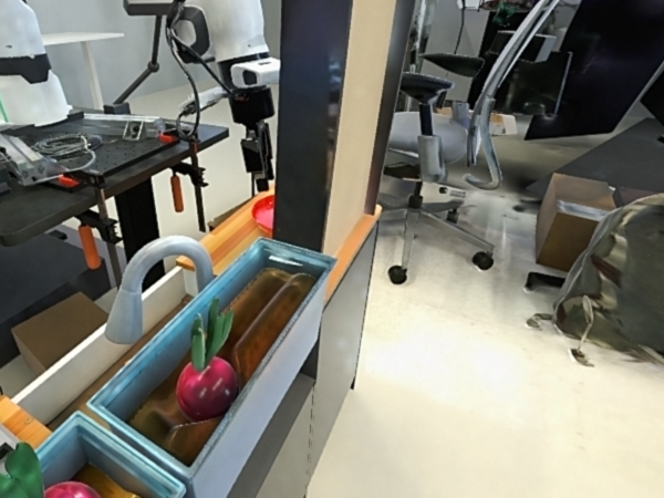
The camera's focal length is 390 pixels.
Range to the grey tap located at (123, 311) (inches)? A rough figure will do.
14 inches

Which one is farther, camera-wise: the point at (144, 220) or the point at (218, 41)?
The point at (144, 220)

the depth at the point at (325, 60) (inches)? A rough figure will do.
16 inches

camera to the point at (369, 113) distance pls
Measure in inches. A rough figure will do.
27 inches

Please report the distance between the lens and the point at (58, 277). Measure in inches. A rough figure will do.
47 inches

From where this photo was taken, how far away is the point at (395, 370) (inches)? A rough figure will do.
51 inches

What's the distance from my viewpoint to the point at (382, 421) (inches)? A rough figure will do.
45 inches

